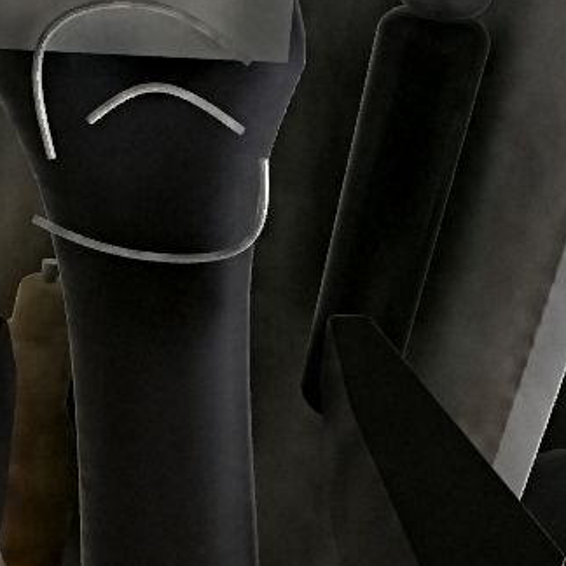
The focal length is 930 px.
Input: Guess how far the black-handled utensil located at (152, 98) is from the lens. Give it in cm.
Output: 9.1 cm
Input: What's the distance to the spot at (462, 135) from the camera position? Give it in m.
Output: 0.118 m
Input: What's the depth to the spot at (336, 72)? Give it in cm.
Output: 13.3 cm
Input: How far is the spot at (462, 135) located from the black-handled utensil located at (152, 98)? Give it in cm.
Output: 4.4 cm
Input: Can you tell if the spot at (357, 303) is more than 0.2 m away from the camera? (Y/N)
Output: N
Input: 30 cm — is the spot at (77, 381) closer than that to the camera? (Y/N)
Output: Y
